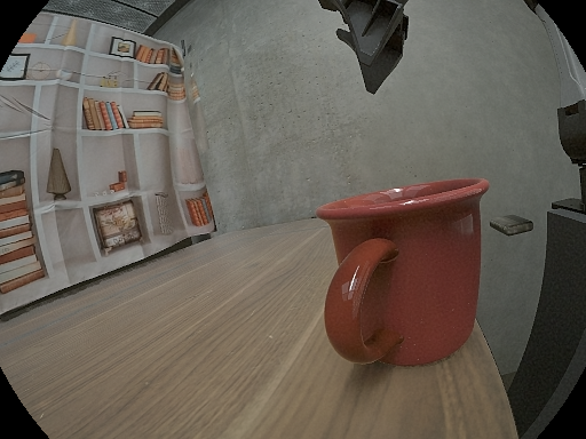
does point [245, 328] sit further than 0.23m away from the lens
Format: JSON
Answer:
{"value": false}
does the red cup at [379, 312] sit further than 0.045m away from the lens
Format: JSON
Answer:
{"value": true}
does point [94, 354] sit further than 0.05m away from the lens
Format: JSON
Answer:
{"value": true}
